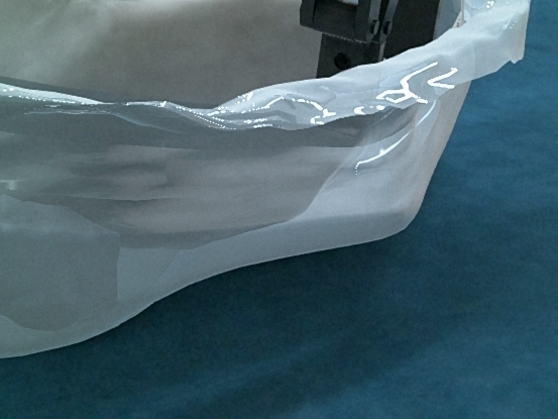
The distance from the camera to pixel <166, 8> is 58.6 cm.
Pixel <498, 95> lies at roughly 76.6 cm from the camera.
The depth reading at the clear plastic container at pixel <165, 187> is 50.0 cm.
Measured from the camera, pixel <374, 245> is 62.7 cm away.
